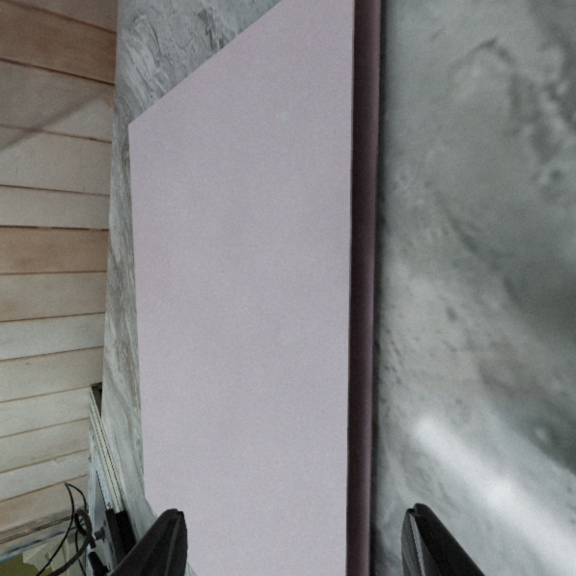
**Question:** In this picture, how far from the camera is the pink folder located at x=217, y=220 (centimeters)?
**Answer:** 19.9 cm

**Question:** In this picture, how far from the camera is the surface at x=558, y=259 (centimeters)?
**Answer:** 9.3 cm

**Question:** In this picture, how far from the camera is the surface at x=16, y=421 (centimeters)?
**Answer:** 62.3 cm

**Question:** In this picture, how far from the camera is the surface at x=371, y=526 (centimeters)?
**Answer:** 14.9 cm

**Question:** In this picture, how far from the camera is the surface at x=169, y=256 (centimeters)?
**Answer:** 25.3 cm

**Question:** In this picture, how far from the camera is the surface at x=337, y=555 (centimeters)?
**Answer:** 14.5 cm

